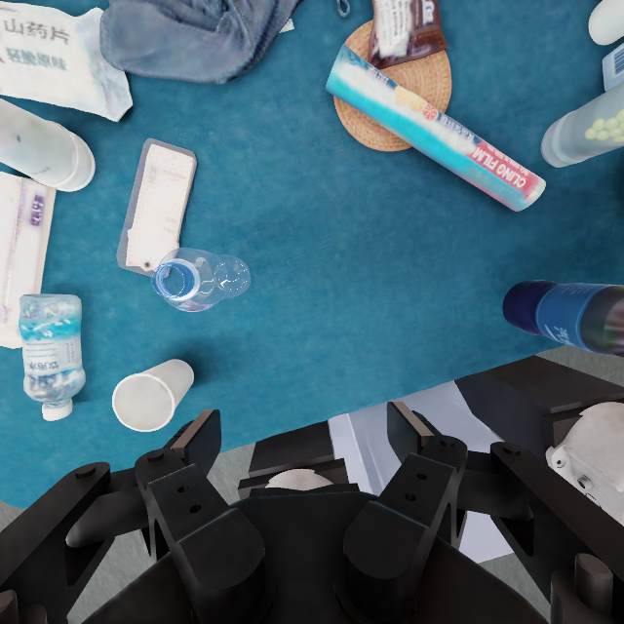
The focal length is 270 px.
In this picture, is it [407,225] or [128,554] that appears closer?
[407,225]

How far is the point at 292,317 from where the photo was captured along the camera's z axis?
392 mm

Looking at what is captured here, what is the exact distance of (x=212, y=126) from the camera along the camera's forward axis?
0.350 metres

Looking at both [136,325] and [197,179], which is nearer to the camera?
[197,179]

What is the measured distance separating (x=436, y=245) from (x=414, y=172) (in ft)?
0.344

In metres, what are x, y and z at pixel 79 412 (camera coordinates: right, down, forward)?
(-0.347, 0.151, 0.400)

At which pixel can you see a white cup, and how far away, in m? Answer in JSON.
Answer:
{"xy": [173, 379], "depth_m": 0.335}

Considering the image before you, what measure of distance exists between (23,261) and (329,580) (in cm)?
49.1

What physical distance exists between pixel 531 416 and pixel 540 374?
105mm

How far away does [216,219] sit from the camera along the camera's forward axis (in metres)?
0.367

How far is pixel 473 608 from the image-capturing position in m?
0.046

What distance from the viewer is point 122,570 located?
1307 mm

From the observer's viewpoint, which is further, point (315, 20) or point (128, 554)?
point (128, 554)

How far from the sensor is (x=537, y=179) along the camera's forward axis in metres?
0.340

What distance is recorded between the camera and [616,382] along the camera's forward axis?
1.271m

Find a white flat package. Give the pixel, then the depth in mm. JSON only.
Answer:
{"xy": [149, 206], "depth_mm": 354}

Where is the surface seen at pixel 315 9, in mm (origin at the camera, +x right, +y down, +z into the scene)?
(4, -379, 335)

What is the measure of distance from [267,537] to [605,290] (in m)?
0.312

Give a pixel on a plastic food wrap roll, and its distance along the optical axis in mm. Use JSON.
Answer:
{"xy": [421, 117], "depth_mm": 318}

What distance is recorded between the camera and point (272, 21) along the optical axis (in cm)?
32.5

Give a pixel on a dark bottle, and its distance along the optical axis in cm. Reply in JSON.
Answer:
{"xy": [572, 325], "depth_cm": 23.8}

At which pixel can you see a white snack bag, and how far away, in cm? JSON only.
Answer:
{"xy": [59, 71], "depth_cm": 29.6}
